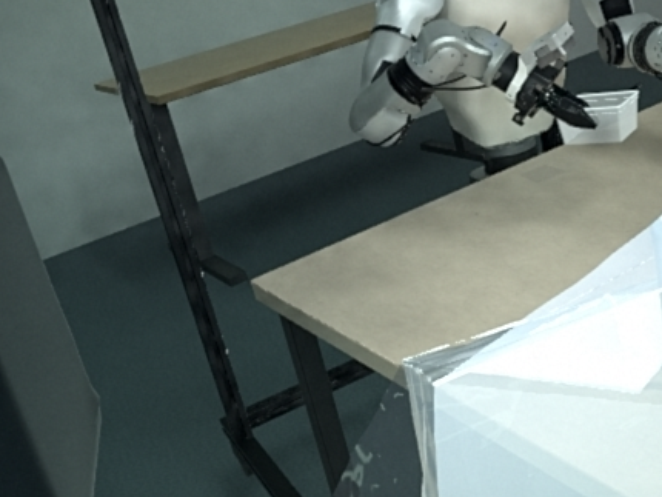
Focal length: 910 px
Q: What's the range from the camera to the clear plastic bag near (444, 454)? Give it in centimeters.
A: ~56 cm
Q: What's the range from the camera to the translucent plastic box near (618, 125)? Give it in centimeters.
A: ~108 cm
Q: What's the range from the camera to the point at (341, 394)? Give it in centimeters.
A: ~241 cm
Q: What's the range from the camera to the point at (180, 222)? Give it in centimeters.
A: ~186 cm
